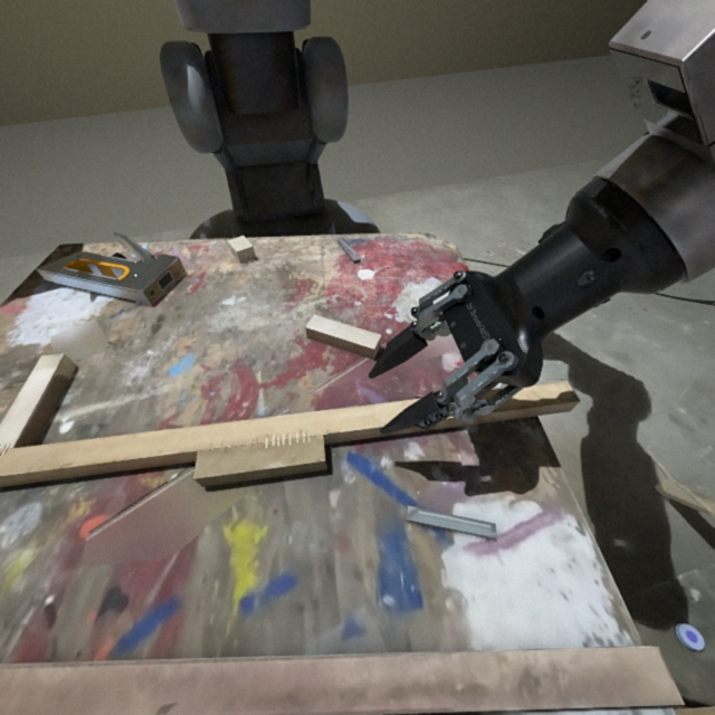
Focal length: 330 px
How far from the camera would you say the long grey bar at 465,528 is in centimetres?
25.1 cm
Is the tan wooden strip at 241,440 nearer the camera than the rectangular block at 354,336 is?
Yes
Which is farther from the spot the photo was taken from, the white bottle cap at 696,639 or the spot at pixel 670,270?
The white bottle cap at 696,639
